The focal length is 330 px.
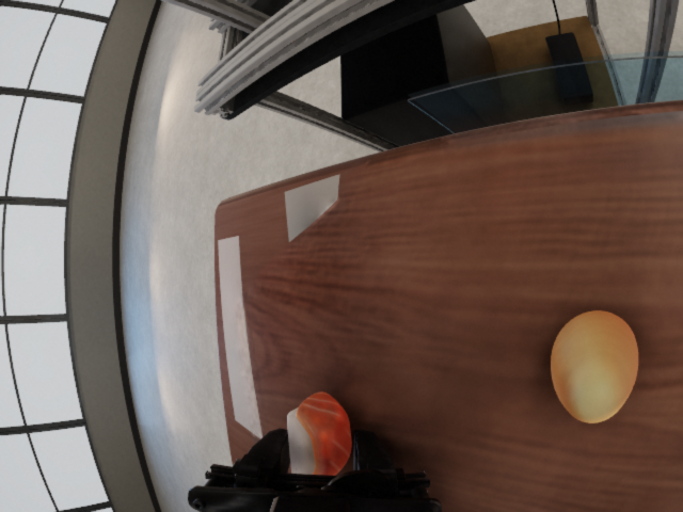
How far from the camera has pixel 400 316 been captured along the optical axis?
152mm

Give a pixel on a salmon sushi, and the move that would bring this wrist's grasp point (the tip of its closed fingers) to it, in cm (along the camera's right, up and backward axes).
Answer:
[312, 449], offset (-0.4, 0.9, 1.6)

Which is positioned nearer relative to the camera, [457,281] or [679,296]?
[679,296]

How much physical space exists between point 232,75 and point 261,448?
27.3cm

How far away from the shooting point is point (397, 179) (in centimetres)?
15.3

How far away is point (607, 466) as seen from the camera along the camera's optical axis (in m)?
0.082

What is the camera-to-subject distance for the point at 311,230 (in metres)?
0.193

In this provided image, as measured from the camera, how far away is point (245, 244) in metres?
0.240

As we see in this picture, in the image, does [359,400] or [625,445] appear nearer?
[625,445]

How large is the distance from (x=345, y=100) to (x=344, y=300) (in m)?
0.340

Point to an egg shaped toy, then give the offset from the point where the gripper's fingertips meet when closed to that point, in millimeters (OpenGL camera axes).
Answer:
(585,342), offset (82, 83, 89)

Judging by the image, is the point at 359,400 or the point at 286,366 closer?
the point at 359,400

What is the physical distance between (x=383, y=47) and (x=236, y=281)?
1.144 ft

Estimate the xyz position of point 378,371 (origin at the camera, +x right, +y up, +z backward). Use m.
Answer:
(0.019, -0.058, -0.160)

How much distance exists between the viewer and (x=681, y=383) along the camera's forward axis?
6.7cm

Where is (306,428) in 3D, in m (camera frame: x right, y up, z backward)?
(-0.017, -0.086, -0.150)

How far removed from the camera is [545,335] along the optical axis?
107 millimetres

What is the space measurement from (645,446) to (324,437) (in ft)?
0.482

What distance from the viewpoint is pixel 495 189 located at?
122mm
